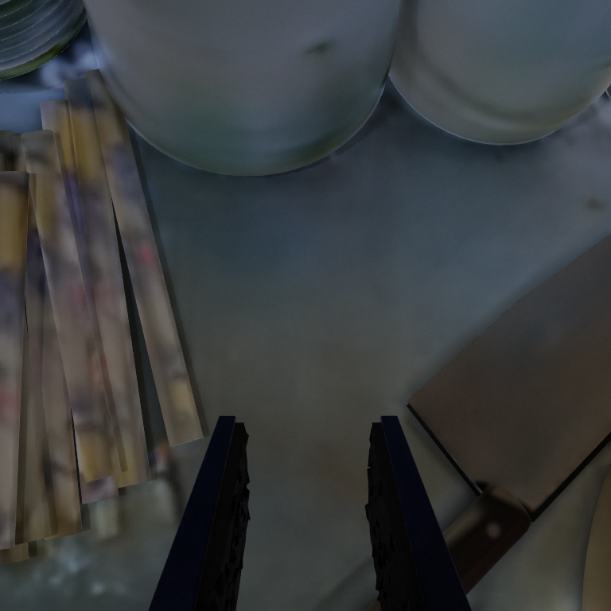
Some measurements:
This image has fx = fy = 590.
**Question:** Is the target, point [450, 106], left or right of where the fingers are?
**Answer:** Right.

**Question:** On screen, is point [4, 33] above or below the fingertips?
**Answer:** Above.

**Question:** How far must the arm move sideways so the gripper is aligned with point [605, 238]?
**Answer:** 19.1 centimetres right.

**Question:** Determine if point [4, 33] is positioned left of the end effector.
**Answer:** Yes.

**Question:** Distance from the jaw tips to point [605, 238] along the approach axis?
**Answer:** 25.6 centimetres.

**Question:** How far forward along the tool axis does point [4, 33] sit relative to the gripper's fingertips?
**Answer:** 22.5 centimetres.

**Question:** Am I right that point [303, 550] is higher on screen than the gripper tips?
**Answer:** No.

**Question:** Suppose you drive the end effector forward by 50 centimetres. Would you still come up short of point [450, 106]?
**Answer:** No.

